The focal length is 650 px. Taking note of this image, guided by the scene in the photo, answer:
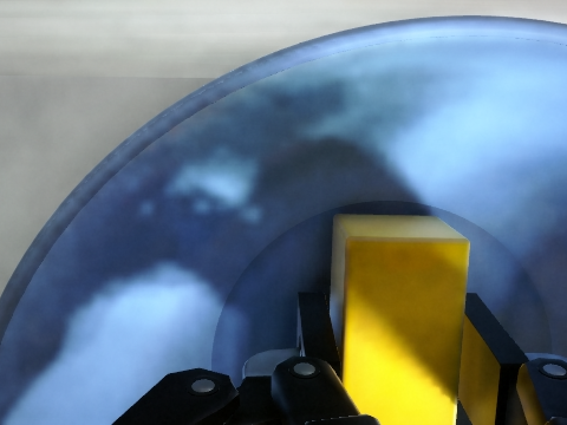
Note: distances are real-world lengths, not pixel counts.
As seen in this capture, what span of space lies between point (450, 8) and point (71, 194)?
4.48 inches

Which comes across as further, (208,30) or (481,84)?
(208,30)

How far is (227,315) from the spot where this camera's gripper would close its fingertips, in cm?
4.1

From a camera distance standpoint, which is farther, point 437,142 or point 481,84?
point 437,142

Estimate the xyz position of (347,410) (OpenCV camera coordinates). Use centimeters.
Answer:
(1.1, 3.3, 10.8)

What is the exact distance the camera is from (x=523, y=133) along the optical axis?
0.489 ft

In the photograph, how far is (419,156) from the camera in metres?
0.16

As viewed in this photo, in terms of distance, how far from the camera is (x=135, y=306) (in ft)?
0.52

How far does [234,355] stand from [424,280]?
0.06 meters

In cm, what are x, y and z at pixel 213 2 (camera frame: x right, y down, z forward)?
(-1.8, -5.4, 16.8)

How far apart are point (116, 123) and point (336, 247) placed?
64 millimetres

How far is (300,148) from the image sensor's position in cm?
15.4

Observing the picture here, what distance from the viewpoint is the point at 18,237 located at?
0.562 feet

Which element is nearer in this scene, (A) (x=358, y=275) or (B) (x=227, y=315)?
(A) (x=358, y=275)

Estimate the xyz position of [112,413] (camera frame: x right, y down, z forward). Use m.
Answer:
(-0.042, 0.049, 0.159)

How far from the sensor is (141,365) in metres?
0.17

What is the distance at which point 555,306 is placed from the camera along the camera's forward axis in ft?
0.57

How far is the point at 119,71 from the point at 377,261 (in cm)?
8.0

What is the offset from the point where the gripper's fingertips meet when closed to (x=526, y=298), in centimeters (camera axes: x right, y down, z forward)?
(3.8, -0.7, 0.6)

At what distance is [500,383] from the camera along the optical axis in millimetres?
130

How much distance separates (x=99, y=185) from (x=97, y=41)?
0.07 m

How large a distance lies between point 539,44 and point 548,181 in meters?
0.06

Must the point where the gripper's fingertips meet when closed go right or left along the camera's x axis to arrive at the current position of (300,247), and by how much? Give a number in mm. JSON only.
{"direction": "left", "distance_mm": 21}

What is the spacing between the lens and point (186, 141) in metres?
0.12
